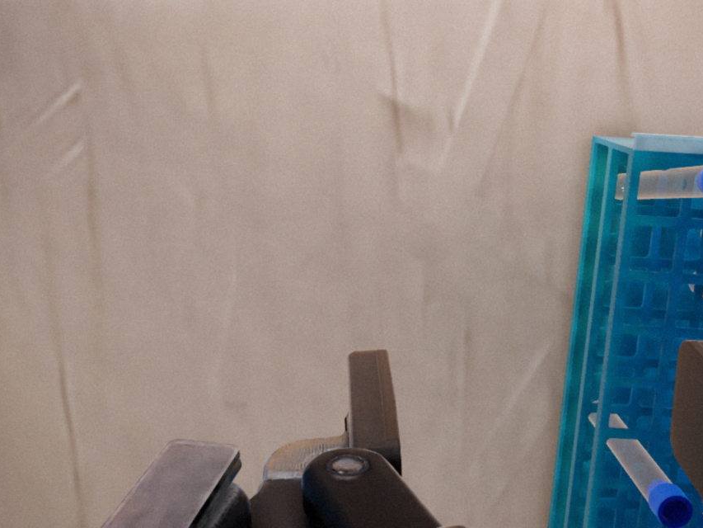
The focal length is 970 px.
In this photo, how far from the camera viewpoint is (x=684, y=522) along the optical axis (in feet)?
1.181

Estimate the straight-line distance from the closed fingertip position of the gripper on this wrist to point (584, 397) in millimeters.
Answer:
276

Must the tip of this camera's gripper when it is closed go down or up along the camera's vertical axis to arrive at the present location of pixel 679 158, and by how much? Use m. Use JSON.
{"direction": "up", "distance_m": 0.063}

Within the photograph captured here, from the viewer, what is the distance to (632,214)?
389mm

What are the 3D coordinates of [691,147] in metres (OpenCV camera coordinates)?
(0.134, -0.046, 0.384)

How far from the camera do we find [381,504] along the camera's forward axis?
0.372 feet

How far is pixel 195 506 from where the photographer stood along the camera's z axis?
107 mm

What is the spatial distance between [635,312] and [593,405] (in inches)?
1.81

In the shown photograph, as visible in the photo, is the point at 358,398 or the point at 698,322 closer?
the point at 358,398

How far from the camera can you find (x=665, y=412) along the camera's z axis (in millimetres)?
437

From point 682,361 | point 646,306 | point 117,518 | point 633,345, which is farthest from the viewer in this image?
point 633,345

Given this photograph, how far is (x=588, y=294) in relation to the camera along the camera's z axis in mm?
456

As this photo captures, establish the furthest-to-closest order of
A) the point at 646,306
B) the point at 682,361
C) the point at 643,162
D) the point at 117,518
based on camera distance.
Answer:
1. the point at 646,306
2. the point at 643,162
3. the point at 682,361
4. the point at 117,518

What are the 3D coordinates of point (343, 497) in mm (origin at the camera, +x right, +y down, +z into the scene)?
(-1, 28, 115)

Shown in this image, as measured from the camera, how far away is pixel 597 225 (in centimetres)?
44.9

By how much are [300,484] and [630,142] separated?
32.8cm

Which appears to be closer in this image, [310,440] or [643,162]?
[310,440]

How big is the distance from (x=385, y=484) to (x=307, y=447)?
0.022 meters

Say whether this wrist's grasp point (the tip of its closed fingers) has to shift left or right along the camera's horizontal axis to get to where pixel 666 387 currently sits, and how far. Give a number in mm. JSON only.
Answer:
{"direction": "right", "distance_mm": 100}

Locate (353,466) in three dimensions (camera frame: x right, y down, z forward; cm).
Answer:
(0.0, 2.5, 12.1)

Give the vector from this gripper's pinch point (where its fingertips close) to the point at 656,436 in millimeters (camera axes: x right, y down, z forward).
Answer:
(97, 51, 236)

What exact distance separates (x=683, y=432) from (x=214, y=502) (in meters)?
0.090

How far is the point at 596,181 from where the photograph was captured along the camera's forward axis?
1.460 feet

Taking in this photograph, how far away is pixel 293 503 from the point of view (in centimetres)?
12.4

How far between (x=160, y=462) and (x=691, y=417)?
0.299 feet

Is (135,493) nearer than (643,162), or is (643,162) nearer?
(135,493)

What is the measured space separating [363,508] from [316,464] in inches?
0.48
